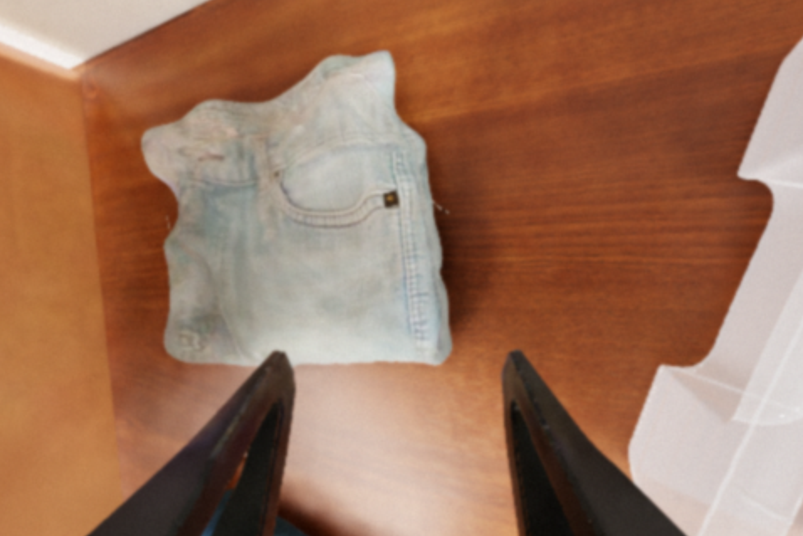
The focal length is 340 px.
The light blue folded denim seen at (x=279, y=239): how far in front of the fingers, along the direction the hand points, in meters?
Roughly 0.136 m.
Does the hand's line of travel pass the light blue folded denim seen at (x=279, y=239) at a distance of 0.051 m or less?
no
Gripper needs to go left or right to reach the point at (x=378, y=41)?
Easy: left.
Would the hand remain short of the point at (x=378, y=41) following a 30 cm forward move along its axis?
no
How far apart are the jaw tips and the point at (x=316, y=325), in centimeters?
Approximately 13.1 cm.
